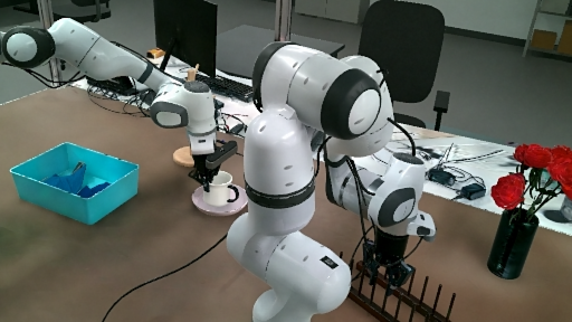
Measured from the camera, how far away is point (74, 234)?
1.560m

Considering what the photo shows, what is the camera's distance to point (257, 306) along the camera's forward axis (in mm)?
1009

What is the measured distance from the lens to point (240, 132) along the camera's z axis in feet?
7.368

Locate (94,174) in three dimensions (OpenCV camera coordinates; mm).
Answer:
(-657, 48, 1840)

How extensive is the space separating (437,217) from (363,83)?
1144 mm

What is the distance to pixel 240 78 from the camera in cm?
282.0

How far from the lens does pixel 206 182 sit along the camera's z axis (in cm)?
166.2

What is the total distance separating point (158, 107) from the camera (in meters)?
1.486

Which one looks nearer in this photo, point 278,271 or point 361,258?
point 278,271

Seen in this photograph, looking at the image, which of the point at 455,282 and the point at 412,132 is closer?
the point at 455,282

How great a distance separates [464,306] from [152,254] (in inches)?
33.70

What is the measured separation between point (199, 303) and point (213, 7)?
1.355 m

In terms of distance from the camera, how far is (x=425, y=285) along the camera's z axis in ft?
4.390

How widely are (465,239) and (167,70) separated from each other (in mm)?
1822

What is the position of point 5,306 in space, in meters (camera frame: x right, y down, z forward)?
(-0.678, 0.352, 1.293)

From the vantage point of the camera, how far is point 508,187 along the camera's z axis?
4.445ft

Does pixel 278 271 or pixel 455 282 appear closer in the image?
pixel 278 271
